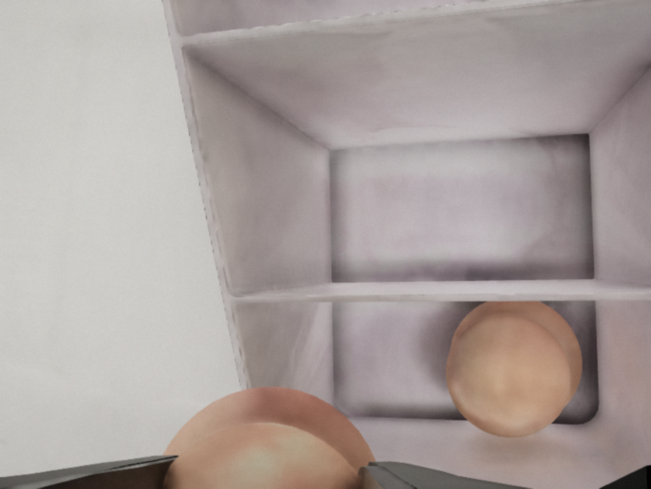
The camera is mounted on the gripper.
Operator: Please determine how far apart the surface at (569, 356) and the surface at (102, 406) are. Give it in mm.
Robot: 175
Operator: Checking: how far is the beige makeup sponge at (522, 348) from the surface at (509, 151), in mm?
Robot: 78
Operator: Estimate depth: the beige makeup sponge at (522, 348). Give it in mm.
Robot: 163
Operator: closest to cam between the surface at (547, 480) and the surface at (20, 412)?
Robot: surface at (547, 480)
